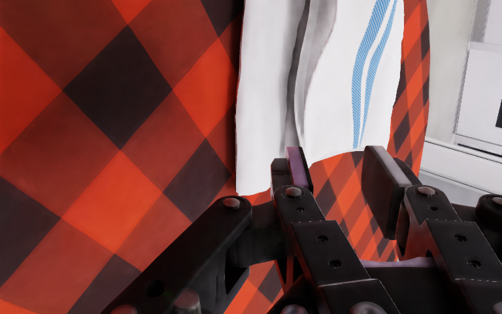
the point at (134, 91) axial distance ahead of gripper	1.2 in.
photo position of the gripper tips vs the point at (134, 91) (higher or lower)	Lower.
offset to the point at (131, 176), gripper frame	3.7 in to the left, 0.7 in down and 1.0 in forward.
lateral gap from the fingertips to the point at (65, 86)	4.3 in to the left.
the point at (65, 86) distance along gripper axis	0.2 in.
